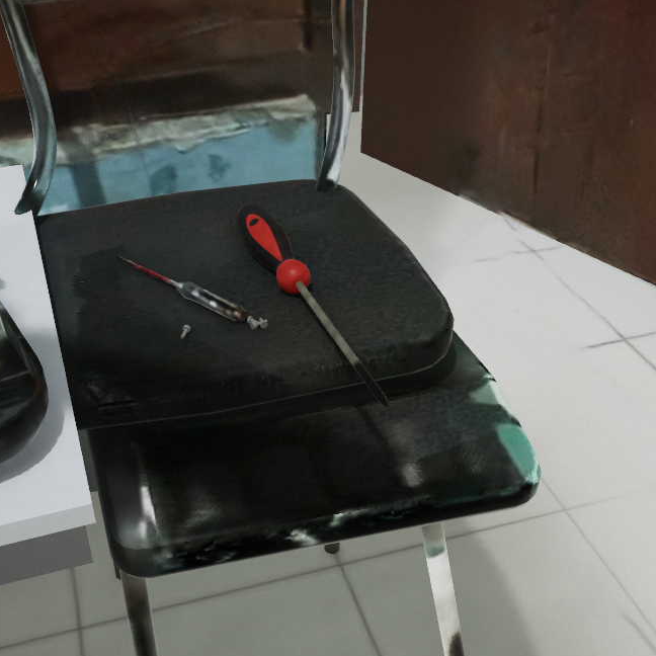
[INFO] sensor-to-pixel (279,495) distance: 57cm
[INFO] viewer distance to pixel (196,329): 63cm
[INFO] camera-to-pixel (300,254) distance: 72cm
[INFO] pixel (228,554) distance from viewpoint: 55cm
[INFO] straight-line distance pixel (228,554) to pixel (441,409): 19cm
